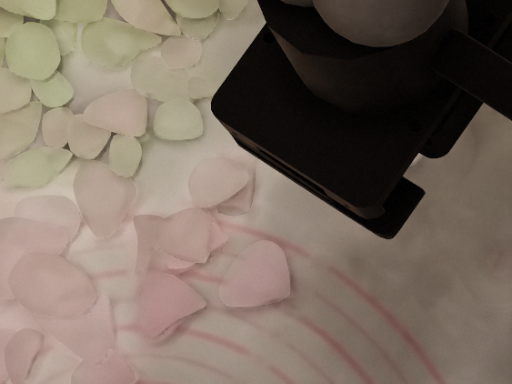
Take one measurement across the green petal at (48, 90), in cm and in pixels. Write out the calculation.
Actual size ≈ 1.6 cm
Opposite edges: (37, 97), (66, 79)
Size in pixels = √((66 - 37)² + (97 - 79)²) = 34 px
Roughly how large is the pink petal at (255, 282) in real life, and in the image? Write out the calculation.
Actual size ≈ 2.8 cm
Opposite edges: (255, 243), (255, 306)
Size in pixels = 306 - 243 = 63 px
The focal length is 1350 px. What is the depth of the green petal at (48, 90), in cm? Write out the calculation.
Depth = focal length · actual size / size in pixels = 1350 · 1.6 / 34 = 63.5 cm
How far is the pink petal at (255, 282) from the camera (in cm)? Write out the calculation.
Depth = focal length · actual size / size in pixels = 1350 · 2.8 / 63 = 60.0 cm
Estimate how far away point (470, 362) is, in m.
0.57
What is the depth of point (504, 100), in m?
0.38
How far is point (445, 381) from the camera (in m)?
0.57
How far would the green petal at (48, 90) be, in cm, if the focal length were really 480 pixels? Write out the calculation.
Depth = focal length · actual size / size in pixels = 480 · 1.6 / 34 = 22.6 cm
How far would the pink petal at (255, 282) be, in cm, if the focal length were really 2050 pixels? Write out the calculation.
Depth = focal length · actual size / size in pixels = 2050 · 2.8 / 63 = 91.1 cm
